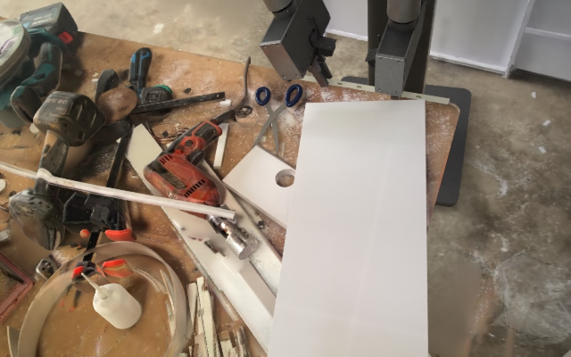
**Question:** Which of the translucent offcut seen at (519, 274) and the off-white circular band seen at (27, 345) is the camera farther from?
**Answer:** Comparing the translucent offcut seen at (519, 274) with the off-white circular band seen at (27, 345), the object at greater depth is the translucent offcut.

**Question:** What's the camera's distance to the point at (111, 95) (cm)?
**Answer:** The depth of the point at (111, 95) is 96.1 cm.

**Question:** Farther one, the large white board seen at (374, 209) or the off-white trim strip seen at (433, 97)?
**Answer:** For the large white board seen at (374, 209) versus the off-white trim strip seen at (433, 97), the deeper object is the off-white trim strip.

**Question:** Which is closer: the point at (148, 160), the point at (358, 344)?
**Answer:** Weighing the point at (148, 160) against the point at (358, 344) for camera distance, the nearer is the point at (358, 344).

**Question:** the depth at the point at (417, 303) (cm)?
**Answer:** In this image, the depth of the point at (417, 303) is roughly 63.6 cm.

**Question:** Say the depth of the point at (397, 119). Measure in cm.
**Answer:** The image puts the point at (397, 119) at a depth of 79.1 cm.

